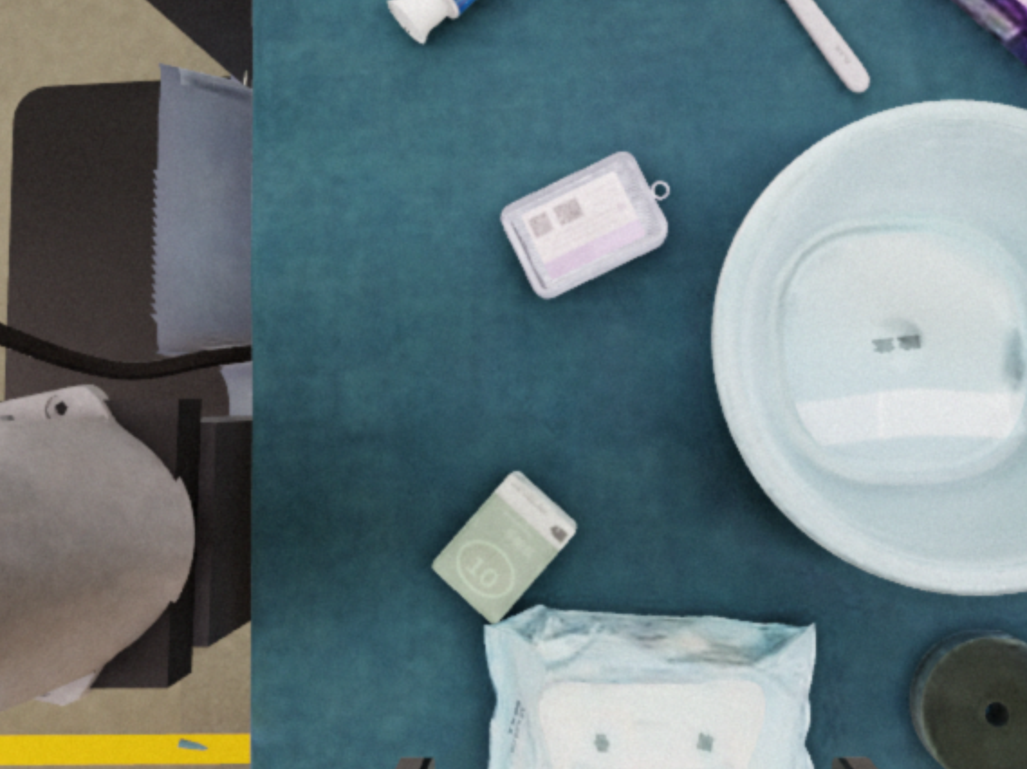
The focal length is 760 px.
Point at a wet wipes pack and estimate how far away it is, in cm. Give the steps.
Location: (706, 699)
Edges: (491, 721), (808, 726)
Size in the image = √((808 − 491)² + (726 − 721)²) = 317 px
True size ≈ 18.1 cm
Depth = focal length × true size / size in the image = 760 × 18.1 / 317 = 43.4 cm
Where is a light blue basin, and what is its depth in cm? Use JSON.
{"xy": [966, 421], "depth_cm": 46.8}
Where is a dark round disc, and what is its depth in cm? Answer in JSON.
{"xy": [948, 712], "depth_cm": 44.0}
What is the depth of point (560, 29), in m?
0.51
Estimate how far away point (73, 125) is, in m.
1.09
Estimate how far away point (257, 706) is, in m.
0.47
